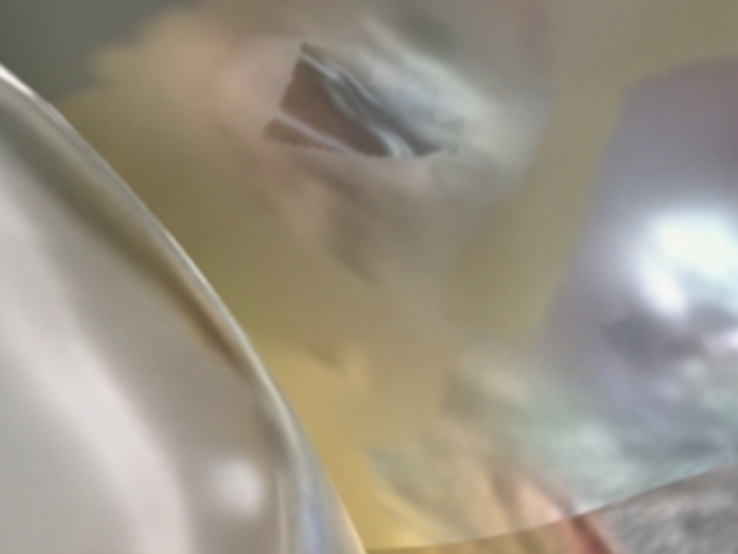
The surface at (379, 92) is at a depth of 26.0 cm.
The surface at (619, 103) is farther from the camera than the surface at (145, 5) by 5.2 cm.
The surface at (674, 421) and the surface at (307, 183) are 10.6 cm apart.
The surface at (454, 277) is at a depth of 28.2 cm.
